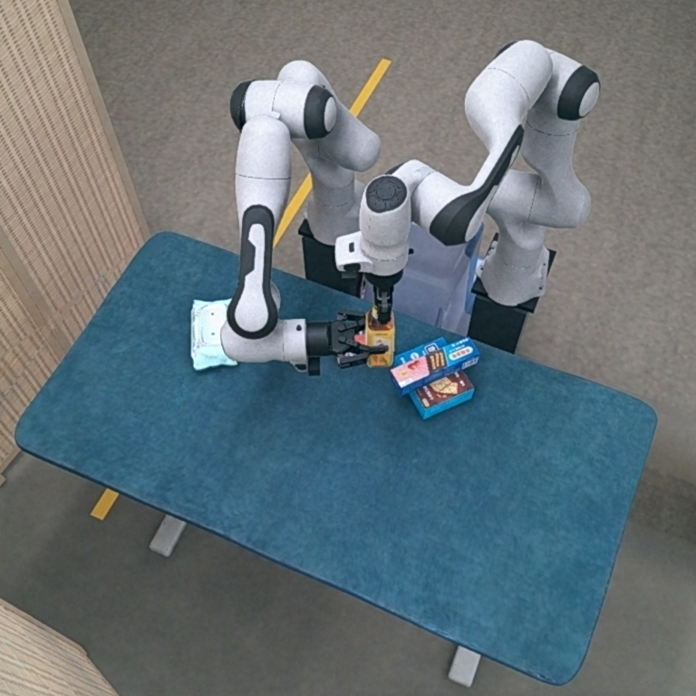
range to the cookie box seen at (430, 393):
1.95 meters
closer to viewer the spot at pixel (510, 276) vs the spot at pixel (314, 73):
the spot at pixel (314, 73)
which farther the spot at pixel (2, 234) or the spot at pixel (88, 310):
the spot at pixel (88, 310)
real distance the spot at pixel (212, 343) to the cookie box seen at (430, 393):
0.55 meters
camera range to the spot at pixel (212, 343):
2.02 meters
